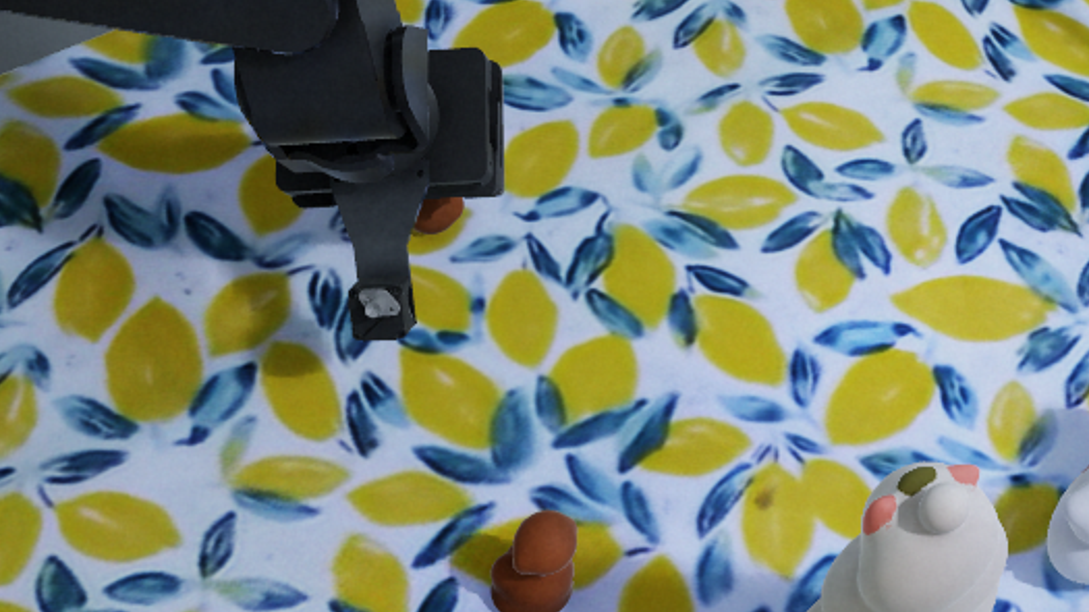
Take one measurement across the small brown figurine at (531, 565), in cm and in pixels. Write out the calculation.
Actual size ~ 3.7 cm
Opposite edges: (493, 562), (574, 569)
Size in pixels = sqrt((574 - 493)**2 + (569 - 562)**2) = 81 px
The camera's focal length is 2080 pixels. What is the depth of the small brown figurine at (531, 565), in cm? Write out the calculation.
Distance from the camera = focal length * actual size / size in pixels = 2080 * 3.7 / 81 = 95.0 cm
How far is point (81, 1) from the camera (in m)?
0.841
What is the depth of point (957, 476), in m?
0.795
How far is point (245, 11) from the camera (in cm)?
84.1
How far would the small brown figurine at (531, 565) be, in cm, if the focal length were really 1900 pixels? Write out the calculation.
Distance from the camera = focal length * actual size / size in pixels = 1900 * 3.7 / 81 = 86.8 cm
